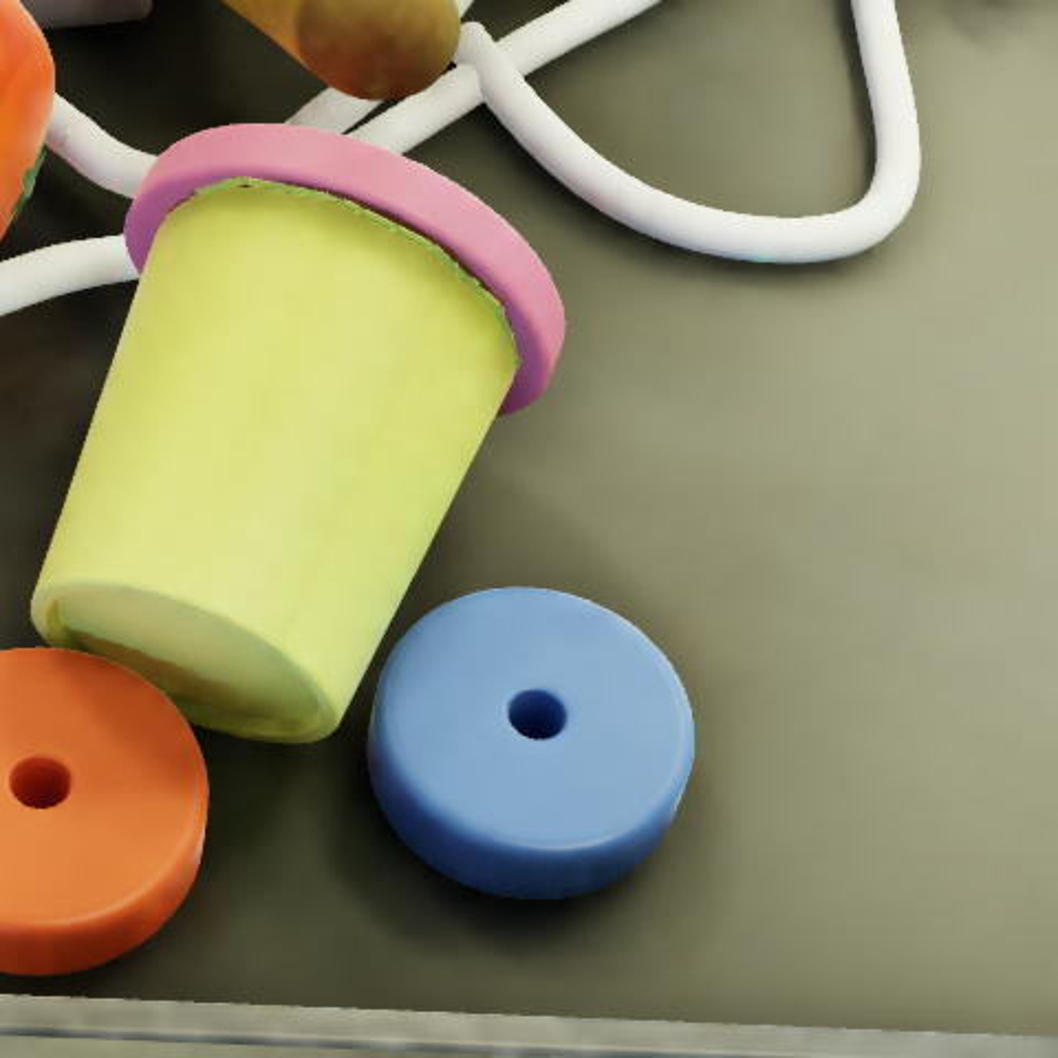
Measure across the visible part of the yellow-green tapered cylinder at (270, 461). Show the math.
Actual size ≈ 4.0 cm
Opposite edges: (108, 379), (429, 542)
Size in pixels = √((429 − 108)² + (542 − 379)²) = 360 px
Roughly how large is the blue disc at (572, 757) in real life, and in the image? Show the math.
Actual size ≈ 3.6 cm
Opposite edges: (374, 692), (681, 794)
Size in pixels = √((681 − 374)² + (794 − 692)²) = 324 px
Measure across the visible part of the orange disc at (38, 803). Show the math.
Actual size ≈ 3.7 cm
Opposite edges: (38, 648), (38, 976)
Size in pixels = 976 − 648 = 328 px
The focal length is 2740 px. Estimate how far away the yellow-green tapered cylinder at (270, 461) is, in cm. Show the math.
Distance = focal length × actual size ÷ size in pixels = 2740 × 4.0 ÷ 360 = 30.4 cm
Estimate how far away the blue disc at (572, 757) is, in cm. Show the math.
Distance = focal length × actual size ÷ size in pixels = 2740 × 3.6 ÷ 324 = 30.4 cm
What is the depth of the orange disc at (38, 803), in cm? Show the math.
Distance = focal length × actual size ÷ size in pixels = 2740 × 3.7 ÷ 328 = 30.9 cm
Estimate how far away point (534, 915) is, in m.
0.304
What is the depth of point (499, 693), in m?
0.308
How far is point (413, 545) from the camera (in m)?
0.305
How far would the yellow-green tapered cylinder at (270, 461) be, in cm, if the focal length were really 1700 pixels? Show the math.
Distance = focal length × actual size ÷ size in pixels = 1700 × 4.0 ÷ 360 = 18.9 cm
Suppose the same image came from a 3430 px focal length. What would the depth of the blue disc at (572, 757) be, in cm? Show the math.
Distance = focal length × actual size ÷ size in pixels = 3430 × 3.6 ÷ 324 = 38.1 cm
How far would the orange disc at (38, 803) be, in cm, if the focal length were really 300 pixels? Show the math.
Distance = focal length × actual size ÷ size in pixels = 300 × 3.7 ÷ 328 = 3.4 cm
